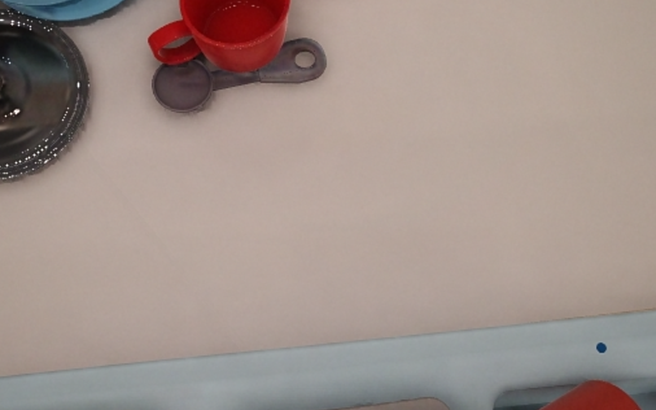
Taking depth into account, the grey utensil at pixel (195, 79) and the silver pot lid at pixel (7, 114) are 10 centimetres apart.
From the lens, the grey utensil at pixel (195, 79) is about 49 centimetres away.
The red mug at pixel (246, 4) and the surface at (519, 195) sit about 18 centimetres from each other.
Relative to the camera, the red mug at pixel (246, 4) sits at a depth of 51 centimetres.
